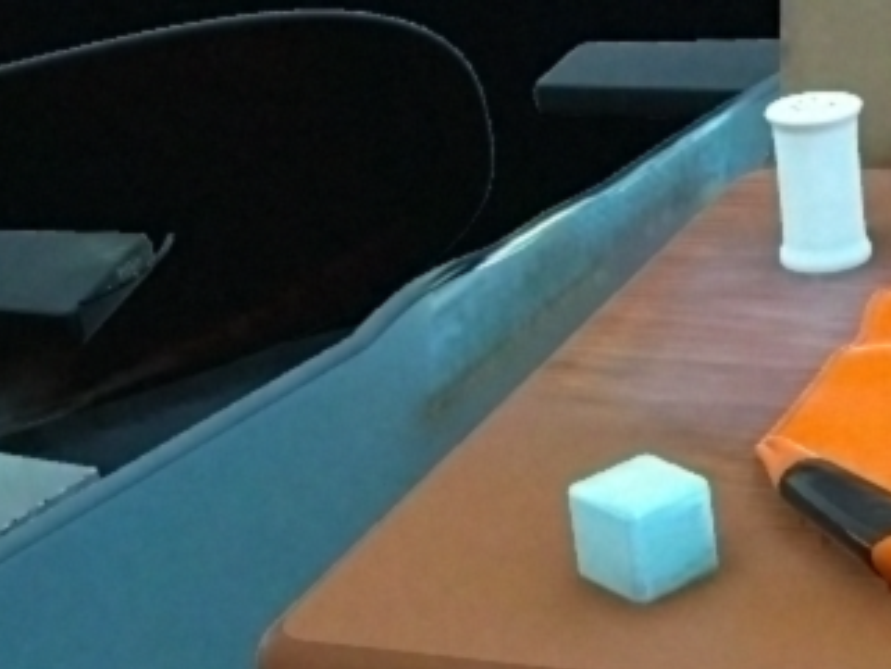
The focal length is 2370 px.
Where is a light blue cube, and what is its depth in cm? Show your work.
Position in the image: (623, 520)
Opposite edges: (575, 539), (713, 520)
Apparent size = sqrt((713 - 575)^2 + (539 - 520)^2) = 139 px
True size ≈ 3.3 cm
Distance from the camera = focal length * true size / apparent size = 2370 * 3.3 / 139 = 56.3 cm
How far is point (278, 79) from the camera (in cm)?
124.1
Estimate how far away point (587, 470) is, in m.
0.63
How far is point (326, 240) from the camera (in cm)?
127.6
